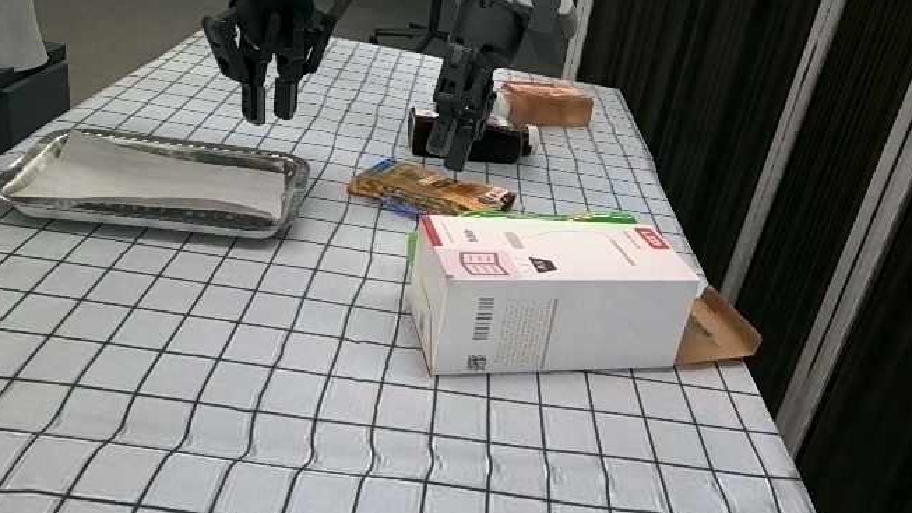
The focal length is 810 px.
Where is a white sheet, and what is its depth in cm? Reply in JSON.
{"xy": [83, 165], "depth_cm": 77.9}
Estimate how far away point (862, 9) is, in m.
1.232
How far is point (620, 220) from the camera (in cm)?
74.1
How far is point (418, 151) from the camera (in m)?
0.967
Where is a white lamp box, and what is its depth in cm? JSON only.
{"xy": [493, 306], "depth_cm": 56.8}
